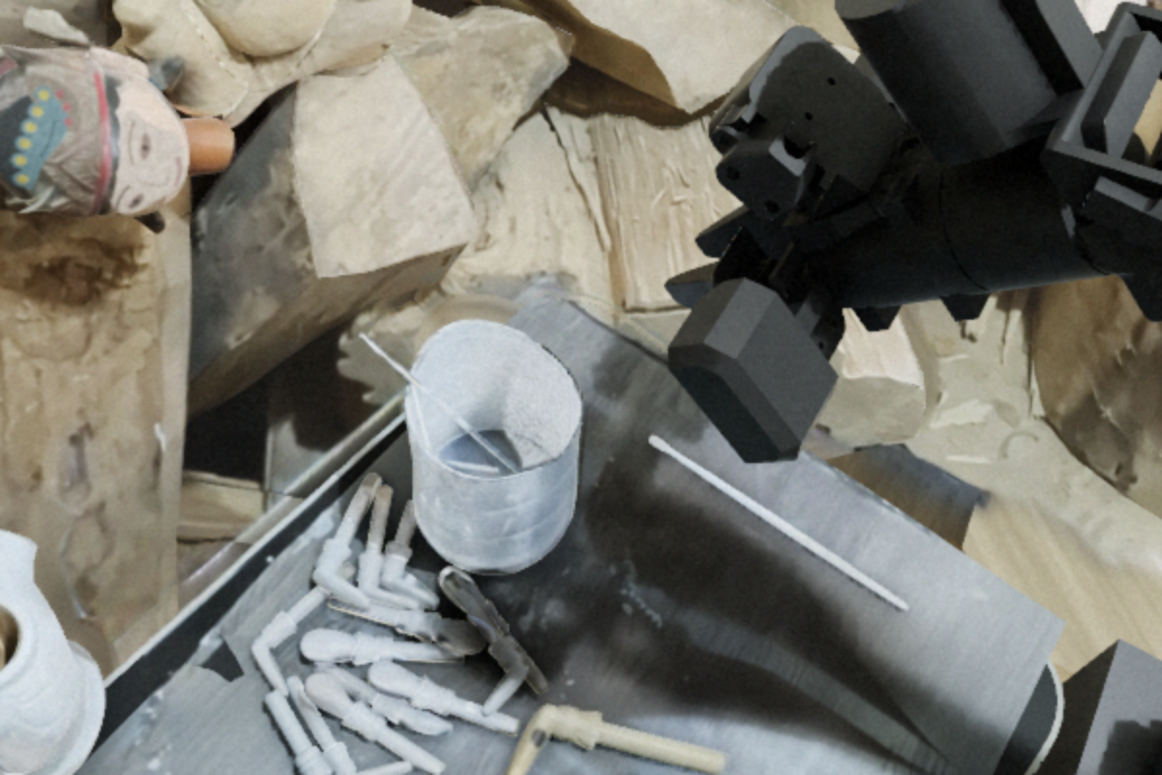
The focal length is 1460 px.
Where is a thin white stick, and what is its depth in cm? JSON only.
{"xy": [781, 522], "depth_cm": 80.4}
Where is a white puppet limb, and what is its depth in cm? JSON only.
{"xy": [372, 557], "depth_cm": 75.2}
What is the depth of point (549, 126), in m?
1.02
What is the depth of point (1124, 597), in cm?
108.4
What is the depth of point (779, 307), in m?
0.52
